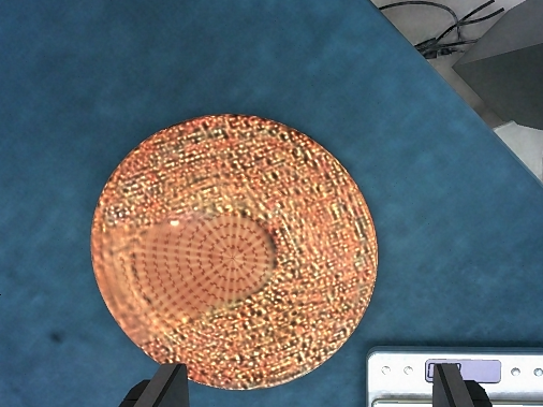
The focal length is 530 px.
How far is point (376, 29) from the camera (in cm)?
26.5
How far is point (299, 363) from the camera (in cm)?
29.5
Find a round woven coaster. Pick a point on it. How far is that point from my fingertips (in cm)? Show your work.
Where the fingertips would meet: pixel (311, 382), depth ≈ 17.5 cm
Round woven coaster: pixel (290, 279), depth ≈ 28.6 cm
Ahead = object depth - fingertip depth = 28.6 - 17.5 = 11.1 cm
Right of the fingertips ≈ -1.8 cm
Down from the fingertips ≈ -1.6 cm
Total distance = √(ahead² + right² + down²) = √(11.1² + (-1.8)² + (-1.6)²) = 11.4 cm
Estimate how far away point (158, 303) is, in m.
0.292
